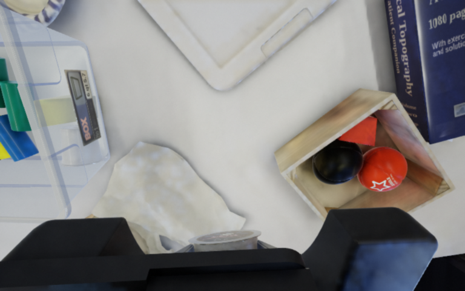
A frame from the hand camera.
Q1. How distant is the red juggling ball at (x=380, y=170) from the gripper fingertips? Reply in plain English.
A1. The distance from the fingertips to the red juggling ball at (x=380, y=170) is 19.6 centimeters.

